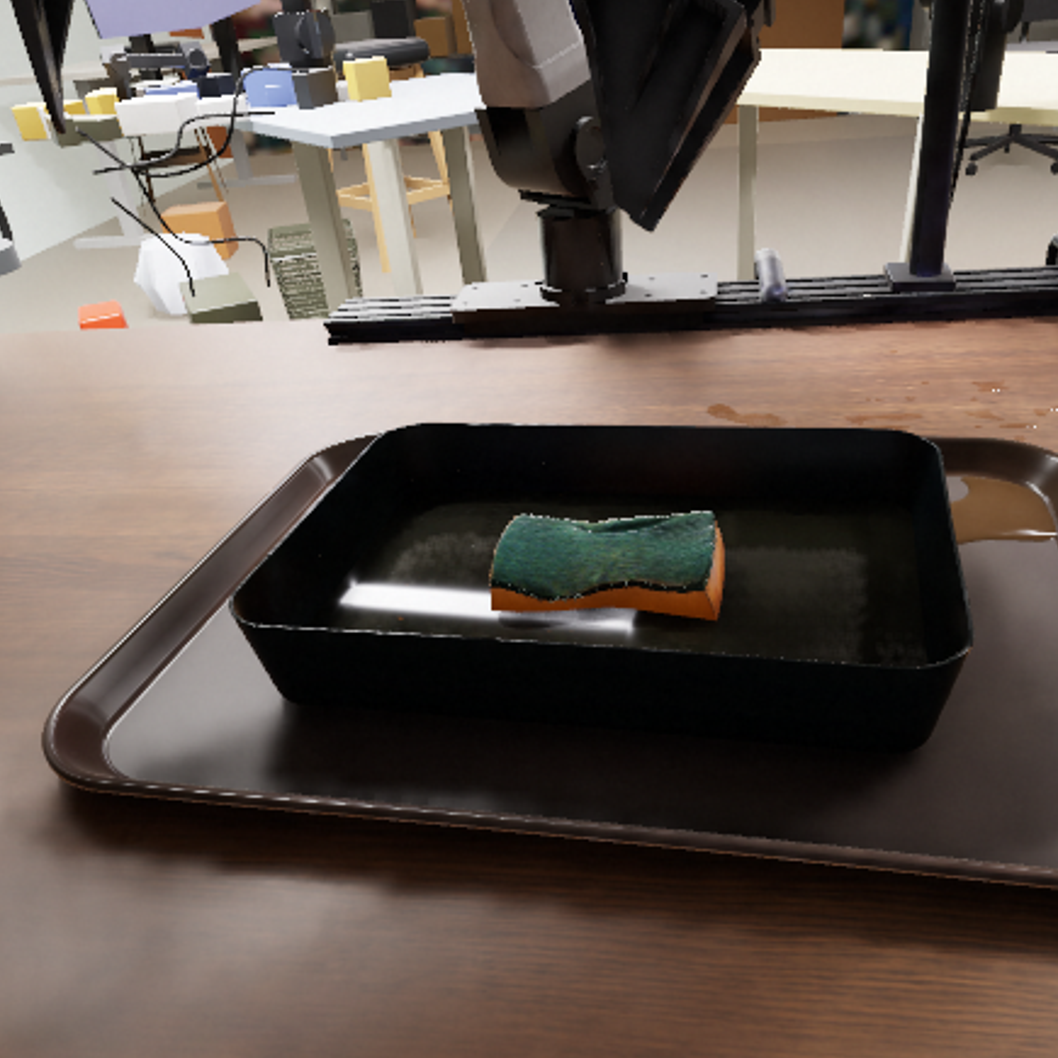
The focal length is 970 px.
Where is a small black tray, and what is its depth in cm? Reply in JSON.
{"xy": [825, 509], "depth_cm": 45.5}
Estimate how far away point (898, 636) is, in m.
0.370
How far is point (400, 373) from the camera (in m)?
0.694
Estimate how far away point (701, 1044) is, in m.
0.254
